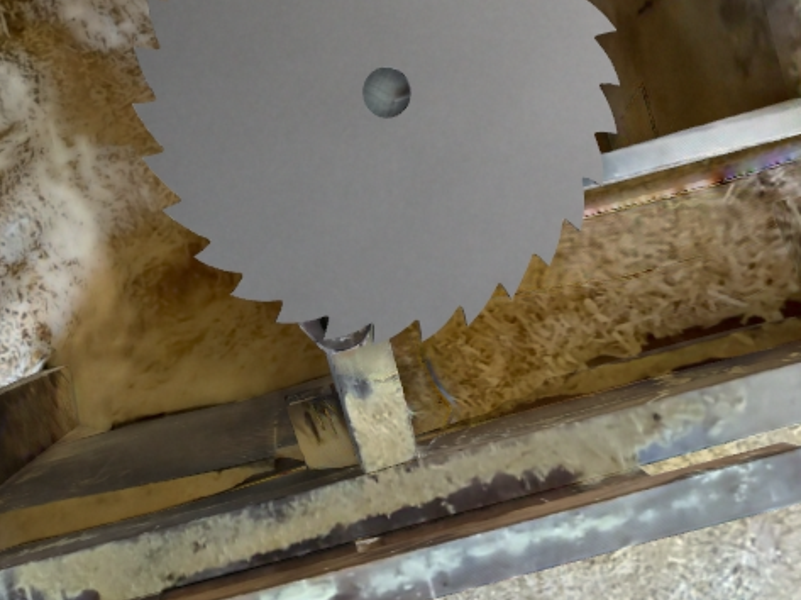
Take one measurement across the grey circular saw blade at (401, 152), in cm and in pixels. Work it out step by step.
Real size ≈ 27.9 cm
Edges: (159, 152), (600, 152)
Size in the image = 600 - 159 = 441 px
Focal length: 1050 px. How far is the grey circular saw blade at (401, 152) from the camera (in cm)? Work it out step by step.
Depth = focal length · real size / size in the image = 1050 · 27.9 / 441 = 66.4 cm
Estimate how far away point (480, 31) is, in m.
0.640
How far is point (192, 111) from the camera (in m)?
0.610
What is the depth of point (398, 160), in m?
0.638
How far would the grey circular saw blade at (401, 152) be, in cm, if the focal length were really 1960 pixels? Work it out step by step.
Depth = focal length · real size / size in the image = 1960 · 27.9 / 441 = 124.0 cm
